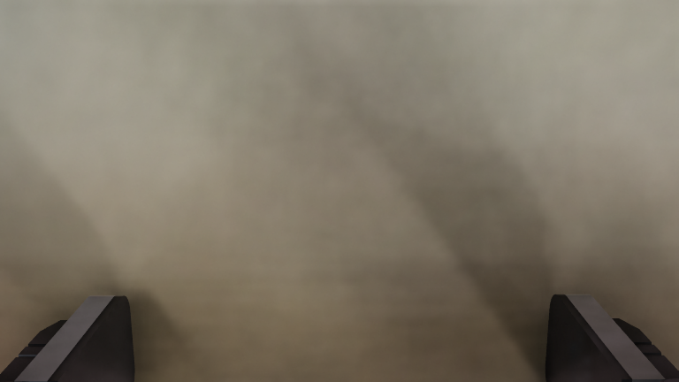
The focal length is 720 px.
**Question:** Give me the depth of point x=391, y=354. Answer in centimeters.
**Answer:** Estimated at 15.0 centimeters.

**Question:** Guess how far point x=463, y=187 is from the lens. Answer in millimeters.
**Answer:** Point x=463, y=187 sits about 148 millimeters away.

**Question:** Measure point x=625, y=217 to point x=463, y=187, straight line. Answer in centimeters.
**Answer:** 3.5 centimeters or so.

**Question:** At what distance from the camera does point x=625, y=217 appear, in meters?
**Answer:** About 0.149 meters.

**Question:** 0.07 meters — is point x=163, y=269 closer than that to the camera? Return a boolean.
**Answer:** false

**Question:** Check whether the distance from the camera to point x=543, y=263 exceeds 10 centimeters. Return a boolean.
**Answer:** true

